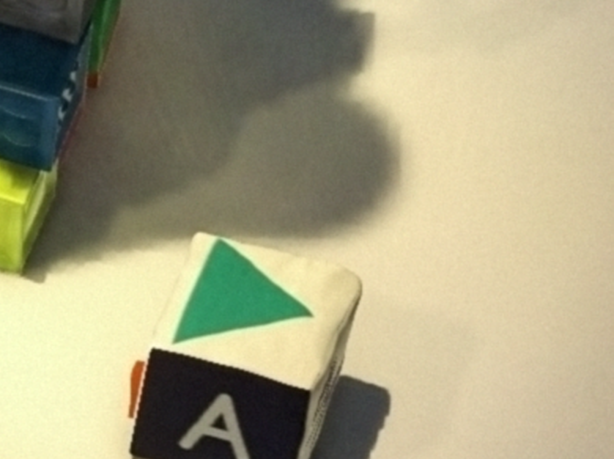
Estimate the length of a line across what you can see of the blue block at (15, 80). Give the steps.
Real size ≈ 6.3 cm
Opposite edges: (6, 160), (22, 29)
Apparent size = sqrt((22 - 6)^2 + (160 - 29)^2) = 132 px
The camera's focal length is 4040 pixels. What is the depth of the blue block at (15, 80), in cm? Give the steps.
Distance = focal length * real size / apparent size = 4040 * 6.3 / 132 = 192.8 cm
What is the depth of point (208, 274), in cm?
182.1
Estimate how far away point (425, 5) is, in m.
2.053
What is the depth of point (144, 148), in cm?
197.6
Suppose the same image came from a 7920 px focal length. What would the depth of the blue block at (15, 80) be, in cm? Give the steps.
Distance = focal length * real size / apparent size = 7920 * 6.3 / 132 = 378.0 cm
